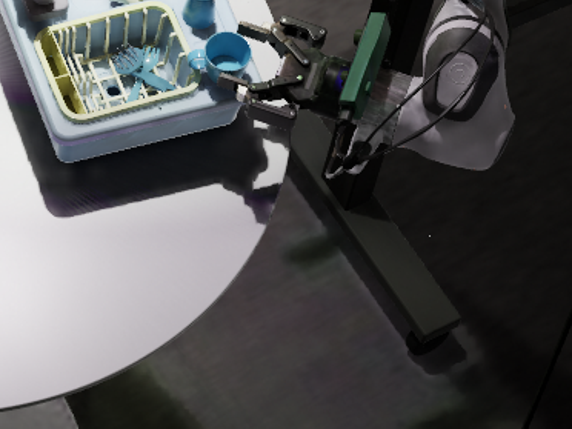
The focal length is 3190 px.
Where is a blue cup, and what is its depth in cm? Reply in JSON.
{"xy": [228, 60], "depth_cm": 387.4}
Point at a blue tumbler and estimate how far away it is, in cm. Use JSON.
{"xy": [202, 8], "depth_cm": 387.2}
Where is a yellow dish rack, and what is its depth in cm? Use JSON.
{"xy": [59, 77], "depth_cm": 383.3}
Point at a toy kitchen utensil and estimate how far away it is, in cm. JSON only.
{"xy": [134, 60], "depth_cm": 391.1}
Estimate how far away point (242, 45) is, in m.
3.858
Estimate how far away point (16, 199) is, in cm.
384.3
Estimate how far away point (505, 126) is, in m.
3.790
